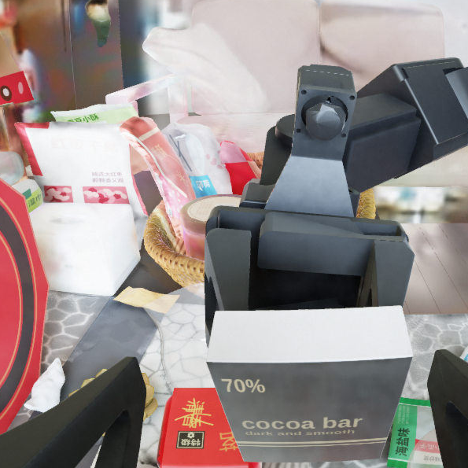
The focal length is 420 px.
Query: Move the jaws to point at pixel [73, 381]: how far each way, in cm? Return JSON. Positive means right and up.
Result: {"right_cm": -22.1, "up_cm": -22.7}
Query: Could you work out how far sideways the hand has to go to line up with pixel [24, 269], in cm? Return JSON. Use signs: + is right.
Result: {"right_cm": -26.3}
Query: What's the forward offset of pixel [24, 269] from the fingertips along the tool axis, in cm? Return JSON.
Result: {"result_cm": 23.8}
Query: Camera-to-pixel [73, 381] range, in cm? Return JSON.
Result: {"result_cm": 37.4}
